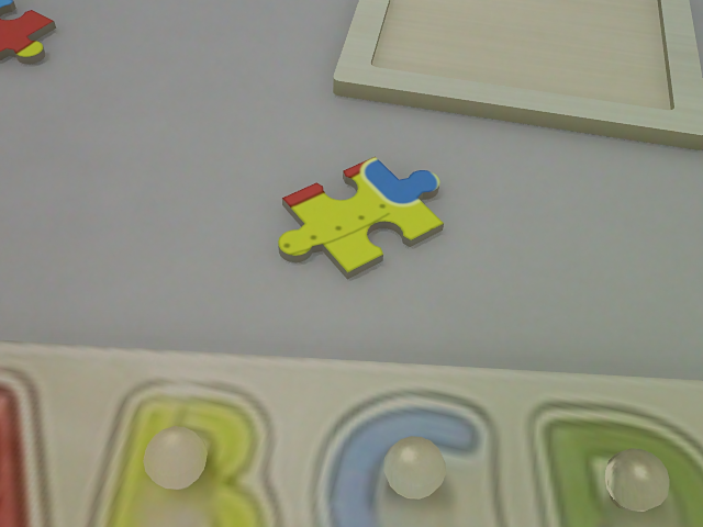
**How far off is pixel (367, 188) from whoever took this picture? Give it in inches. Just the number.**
7.8

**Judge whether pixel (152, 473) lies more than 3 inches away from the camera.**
Yes

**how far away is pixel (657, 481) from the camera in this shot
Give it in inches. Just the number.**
5.3

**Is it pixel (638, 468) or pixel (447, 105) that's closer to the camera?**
pixel (638, 468)

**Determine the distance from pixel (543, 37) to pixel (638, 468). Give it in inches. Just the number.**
6.0

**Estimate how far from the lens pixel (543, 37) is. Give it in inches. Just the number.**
9.7

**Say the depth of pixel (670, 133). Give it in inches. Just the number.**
8.5

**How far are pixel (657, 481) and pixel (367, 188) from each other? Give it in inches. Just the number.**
3.9

